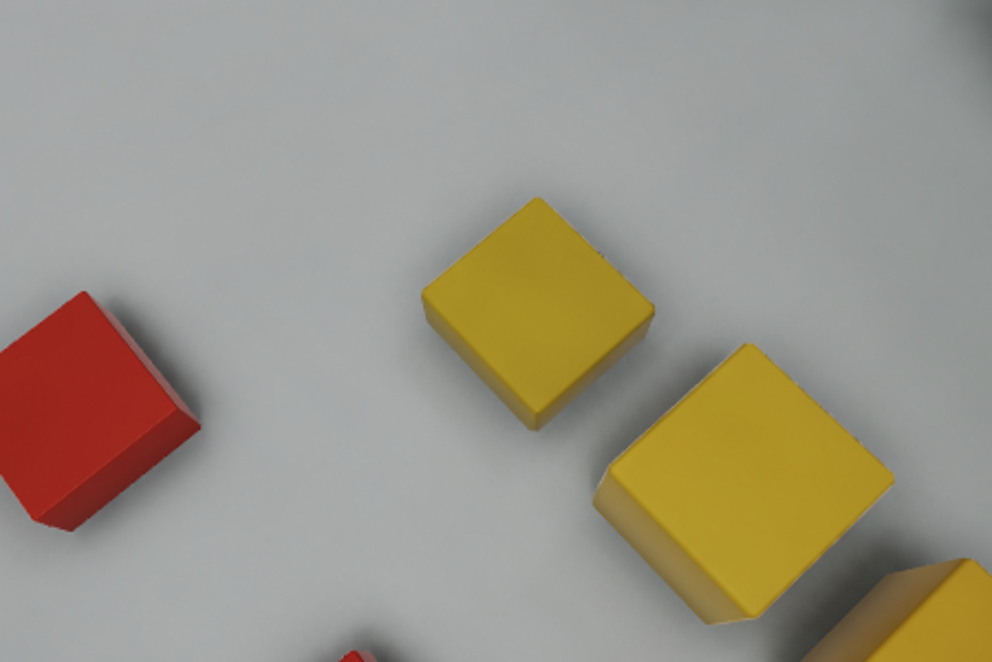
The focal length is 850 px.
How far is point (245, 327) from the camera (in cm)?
16.0
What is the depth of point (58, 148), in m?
0.172
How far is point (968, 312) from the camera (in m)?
0.154
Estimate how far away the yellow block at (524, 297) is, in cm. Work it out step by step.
Physical size ≈ 3.1 cm
Opposite edges: (475, 244), (600, 377)
Apparent size = √((600 - 475)² + (377 - 244)²) = 183 px
Depth = focal length · physical size / apparent size = 850 · 3.1 / 183 = 14.4 cm
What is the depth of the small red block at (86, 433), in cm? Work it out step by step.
Physical size ≈ 3.2 cm
Opposite edges: (12, 342), (129, 487)
Apparent size = √((129 - 12)² + (487 - 342)²) = 186 px
Depth = focal length · physical size / apparent size = 850 · 3.2 / 186 = 14.6 cm
